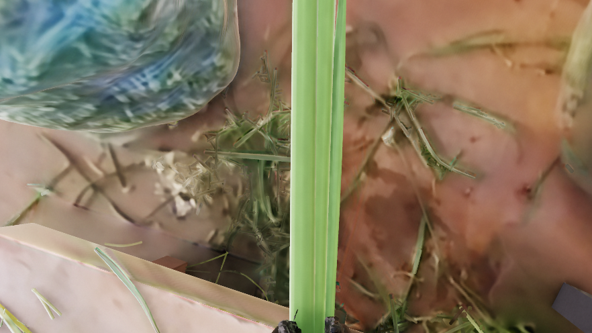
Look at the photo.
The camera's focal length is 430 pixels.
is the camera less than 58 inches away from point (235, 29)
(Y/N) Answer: Y.
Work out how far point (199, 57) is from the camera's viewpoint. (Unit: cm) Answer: 59.6 centimeters.
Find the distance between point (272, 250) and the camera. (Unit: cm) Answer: 69.3 centimeters.
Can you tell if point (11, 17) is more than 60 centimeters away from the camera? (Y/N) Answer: N.
